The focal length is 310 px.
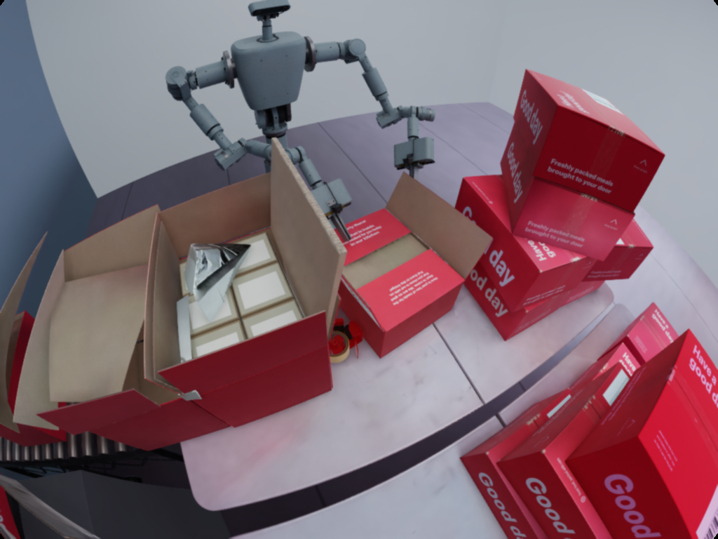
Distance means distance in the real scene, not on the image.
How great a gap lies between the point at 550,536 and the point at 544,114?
95.4 centimetres

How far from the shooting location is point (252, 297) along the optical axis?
68.7 cm

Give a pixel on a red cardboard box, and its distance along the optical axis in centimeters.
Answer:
(400, 289), 86.9 centimeters

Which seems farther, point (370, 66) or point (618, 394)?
point (370, 66)

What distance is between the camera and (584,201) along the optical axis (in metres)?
0.594

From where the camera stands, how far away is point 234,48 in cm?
89.3

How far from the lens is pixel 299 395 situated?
76.4 centimetres

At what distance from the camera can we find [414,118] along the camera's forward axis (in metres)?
1.017

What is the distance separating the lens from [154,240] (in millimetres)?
608

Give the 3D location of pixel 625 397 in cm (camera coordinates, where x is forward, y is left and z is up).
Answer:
(39.7, -51.3, -24.7)

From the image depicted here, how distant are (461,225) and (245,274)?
0.630 metres

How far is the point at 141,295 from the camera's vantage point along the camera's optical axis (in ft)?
2.146

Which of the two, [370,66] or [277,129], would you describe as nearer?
[370,66]

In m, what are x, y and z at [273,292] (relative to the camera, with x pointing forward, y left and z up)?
(0.698, 0.201, -0.053)

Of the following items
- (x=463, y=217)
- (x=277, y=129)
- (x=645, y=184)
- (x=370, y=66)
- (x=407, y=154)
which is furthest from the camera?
(x=277, y=129)

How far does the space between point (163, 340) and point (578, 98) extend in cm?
110.6

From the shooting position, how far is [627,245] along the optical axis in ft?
2.436

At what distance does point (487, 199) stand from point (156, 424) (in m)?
1.089
